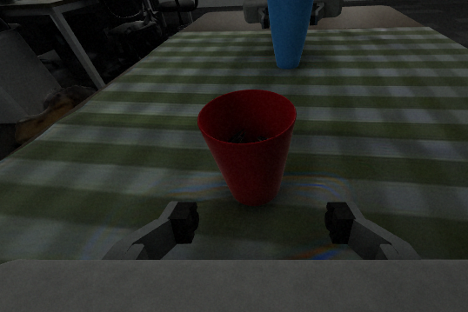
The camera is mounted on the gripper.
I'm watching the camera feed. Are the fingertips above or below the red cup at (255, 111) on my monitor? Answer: below
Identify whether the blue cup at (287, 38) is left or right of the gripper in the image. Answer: right
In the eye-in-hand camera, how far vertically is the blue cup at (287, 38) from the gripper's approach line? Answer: 116 mm up
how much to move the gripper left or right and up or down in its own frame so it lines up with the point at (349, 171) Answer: 87 mm to the right, then 17 mm down
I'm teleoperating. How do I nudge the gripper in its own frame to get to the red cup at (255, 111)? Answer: 6 mm to the left, then 44 mm up, then 73 mm forward
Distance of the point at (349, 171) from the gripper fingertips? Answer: 118 mm
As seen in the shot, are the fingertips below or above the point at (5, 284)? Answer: above
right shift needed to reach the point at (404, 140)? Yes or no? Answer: yes
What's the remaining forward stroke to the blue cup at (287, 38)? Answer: 294 mm
